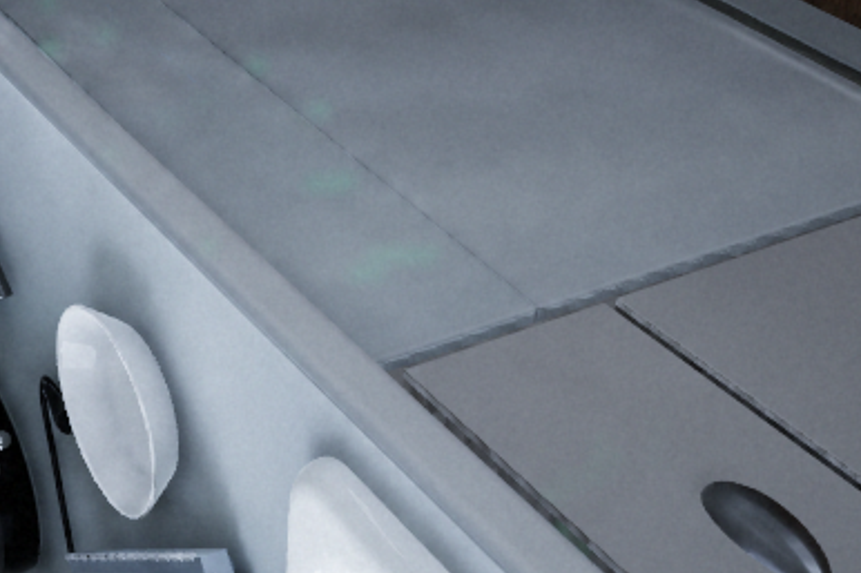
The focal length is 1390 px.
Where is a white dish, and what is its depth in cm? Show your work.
Location: (132, 406)
Endpoints: (91, 308), (149, 511)
Size in pixels = √((149 − 91)² + (511 − 308)²) = 211 px
Real size ≈ 14.3 cm
Depth = focal length × real size / size in pixels = 1390 × 14.3 / 211 = 94.2 cm
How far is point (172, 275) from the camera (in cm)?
88.1
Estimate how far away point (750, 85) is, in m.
1.207
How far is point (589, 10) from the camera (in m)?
1.311
